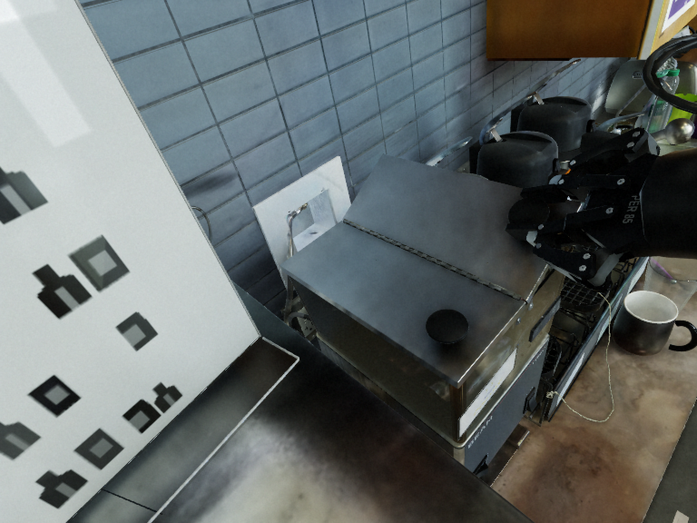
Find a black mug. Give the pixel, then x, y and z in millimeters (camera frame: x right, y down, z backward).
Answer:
(643, 331), at (536, 128, -700)

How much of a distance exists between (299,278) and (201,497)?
261 mm

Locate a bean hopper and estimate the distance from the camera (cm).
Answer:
(375,300), 40.3 cm

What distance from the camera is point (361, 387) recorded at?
262mm

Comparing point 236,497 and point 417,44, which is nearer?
point 236,497

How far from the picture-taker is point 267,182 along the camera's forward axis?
569 mm

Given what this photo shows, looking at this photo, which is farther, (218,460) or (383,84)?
(383,84)

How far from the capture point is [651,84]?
9.04 inches

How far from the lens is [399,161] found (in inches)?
20.27

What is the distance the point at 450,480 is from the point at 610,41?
31.51 inches

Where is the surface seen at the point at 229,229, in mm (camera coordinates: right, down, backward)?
(-171, -46, -551)

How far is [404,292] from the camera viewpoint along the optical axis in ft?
1.32

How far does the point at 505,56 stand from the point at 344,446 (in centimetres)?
86.4

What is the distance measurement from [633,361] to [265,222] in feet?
2.40

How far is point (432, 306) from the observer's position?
1.252 ft

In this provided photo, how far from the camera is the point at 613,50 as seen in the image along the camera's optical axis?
68.0cm

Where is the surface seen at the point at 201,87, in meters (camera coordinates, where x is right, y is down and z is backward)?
(-0.177, -0.208, -0.461)

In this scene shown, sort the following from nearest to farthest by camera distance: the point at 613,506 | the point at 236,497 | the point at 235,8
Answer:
the point at 236,497, the point at 235,8, the point at 613,506

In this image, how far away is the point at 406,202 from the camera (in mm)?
483
